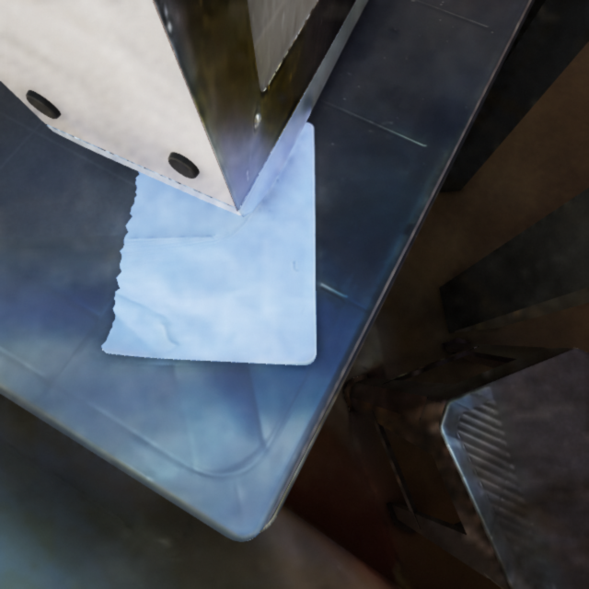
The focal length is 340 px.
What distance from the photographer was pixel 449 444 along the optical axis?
19.43 inches

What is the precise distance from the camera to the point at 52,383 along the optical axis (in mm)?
279

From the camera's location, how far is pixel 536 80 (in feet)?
2.314

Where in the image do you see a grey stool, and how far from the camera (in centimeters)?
(536,401), 50.9 centimeters

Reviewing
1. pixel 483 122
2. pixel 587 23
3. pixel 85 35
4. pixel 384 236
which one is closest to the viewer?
pixel 85 35

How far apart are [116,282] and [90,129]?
0.123 metres

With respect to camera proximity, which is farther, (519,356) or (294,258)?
(519,356)

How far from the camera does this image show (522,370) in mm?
521

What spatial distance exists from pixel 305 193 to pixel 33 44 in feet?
0.685

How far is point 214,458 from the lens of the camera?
0.264 meters

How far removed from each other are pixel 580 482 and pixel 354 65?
62.7 cm

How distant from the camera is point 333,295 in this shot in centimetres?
29.8

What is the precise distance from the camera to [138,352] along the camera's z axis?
272 mm

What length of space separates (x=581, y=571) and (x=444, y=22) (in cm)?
71.3

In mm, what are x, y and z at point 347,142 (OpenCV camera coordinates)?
(53, -152, 338)

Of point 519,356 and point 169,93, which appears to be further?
point 519,356

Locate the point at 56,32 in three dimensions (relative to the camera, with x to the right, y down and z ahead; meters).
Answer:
(-0.112, -0.124, 0.160)

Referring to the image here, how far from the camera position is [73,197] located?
32.3 cm
